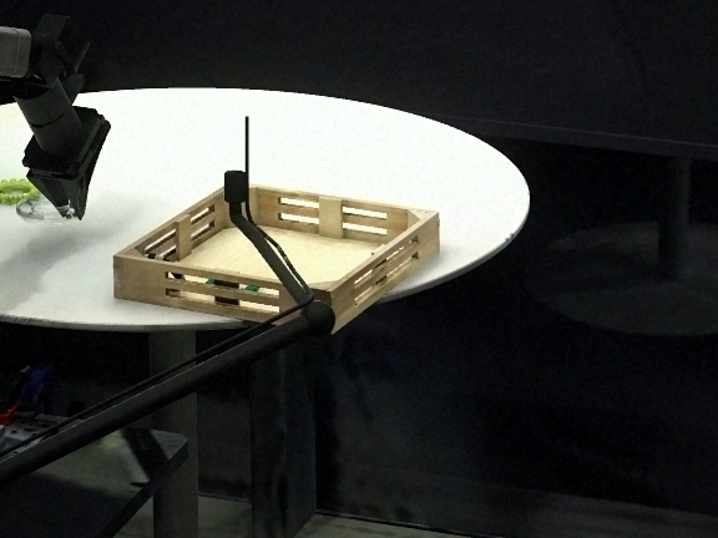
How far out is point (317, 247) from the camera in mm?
4110

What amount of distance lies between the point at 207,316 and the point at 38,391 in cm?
21.2

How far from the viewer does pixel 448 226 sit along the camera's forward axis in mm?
4189

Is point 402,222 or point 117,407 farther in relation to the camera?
point 402,222

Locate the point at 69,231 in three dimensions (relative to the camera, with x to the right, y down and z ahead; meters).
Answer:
(-0.356, -0.047, 4.180)

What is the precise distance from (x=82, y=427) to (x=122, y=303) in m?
0.619

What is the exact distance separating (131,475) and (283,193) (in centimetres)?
53.2

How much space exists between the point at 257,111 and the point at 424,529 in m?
1.365

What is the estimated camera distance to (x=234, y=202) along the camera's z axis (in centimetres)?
372.5

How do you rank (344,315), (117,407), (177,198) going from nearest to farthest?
(117,407) < (344,315) < (177,198)

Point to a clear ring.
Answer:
[40,213]

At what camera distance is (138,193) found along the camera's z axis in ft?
14.144

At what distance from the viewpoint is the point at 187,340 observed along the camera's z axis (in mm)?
4355

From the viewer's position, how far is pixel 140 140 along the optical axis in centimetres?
451.7

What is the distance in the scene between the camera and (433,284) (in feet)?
13.161

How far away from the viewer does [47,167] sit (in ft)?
13.396

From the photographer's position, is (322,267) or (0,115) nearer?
(322,267)

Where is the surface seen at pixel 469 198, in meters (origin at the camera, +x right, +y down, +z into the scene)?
(0.139, -0.089, 4.286)
